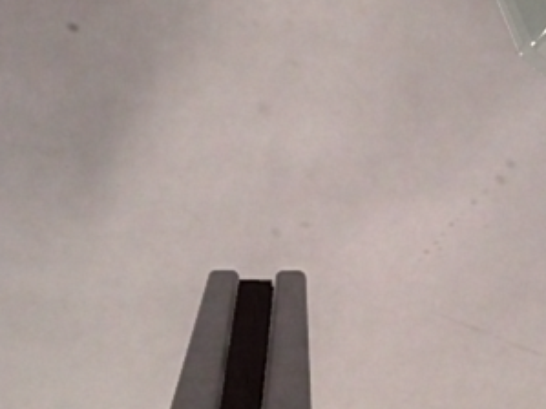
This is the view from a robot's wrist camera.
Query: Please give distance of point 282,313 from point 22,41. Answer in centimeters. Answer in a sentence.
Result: In the real scene, point 282,313 and point 22,41 are separated by 6.9 centimeters, point to point.
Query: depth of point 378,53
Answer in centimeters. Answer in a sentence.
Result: From the lens, point 378,53 is about 20.7 centimeters away.
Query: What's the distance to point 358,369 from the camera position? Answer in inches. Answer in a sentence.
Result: The z-distance from the camera to point 358,369 is 10.1 inches.
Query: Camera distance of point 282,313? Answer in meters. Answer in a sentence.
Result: Point 282,313 appears at a camera distance of 0.161 meters.
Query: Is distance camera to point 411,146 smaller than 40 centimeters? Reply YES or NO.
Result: YES
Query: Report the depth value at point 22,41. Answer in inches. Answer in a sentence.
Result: Point 22,41 lies at roughly 7.9 inches from the camera.
